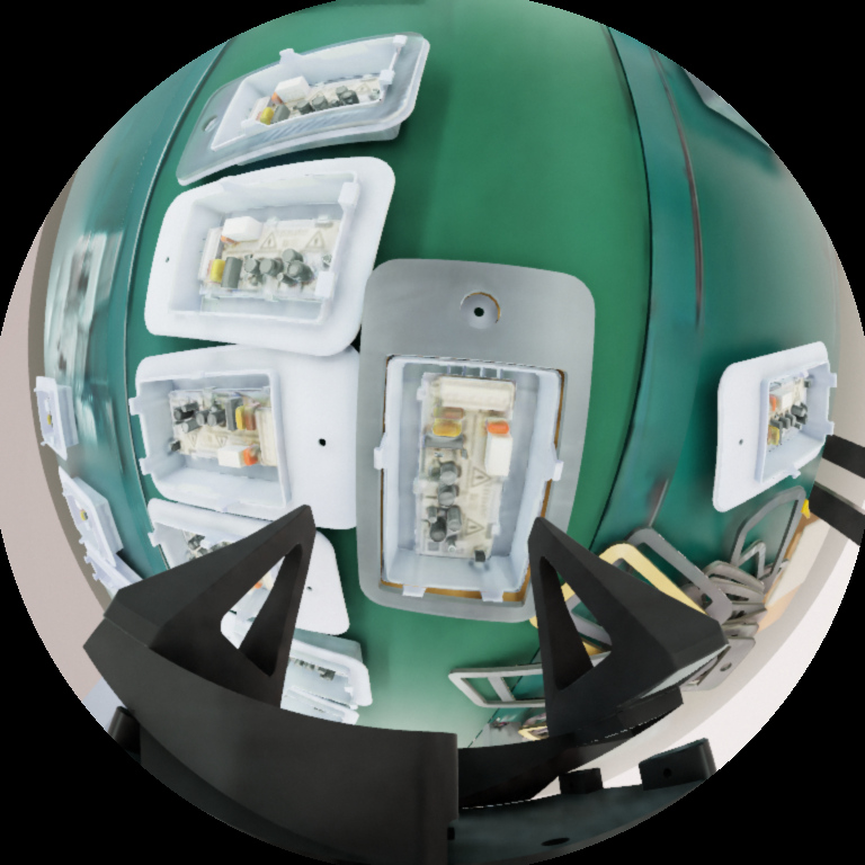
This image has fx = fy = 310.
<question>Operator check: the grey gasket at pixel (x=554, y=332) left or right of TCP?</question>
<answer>right</answer>
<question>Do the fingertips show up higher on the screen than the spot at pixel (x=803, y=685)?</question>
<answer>yes</answer>
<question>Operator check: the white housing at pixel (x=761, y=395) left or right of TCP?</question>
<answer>right</answer>
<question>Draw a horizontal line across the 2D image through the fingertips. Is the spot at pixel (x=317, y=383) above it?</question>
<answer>yes</answer>
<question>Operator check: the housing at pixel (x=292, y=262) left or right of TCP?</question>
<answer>left</answer>
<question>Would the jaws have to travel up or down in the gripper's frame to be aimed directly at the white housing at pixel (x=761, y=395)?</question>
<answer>up</answer>
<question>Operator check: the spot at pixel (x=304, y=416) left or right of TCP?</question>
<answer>left</answer>
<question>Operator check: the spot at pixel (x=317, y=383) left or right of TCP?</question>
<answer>left</answer>
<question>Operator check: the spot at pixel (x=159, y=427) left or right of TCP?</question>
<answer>left</answer>
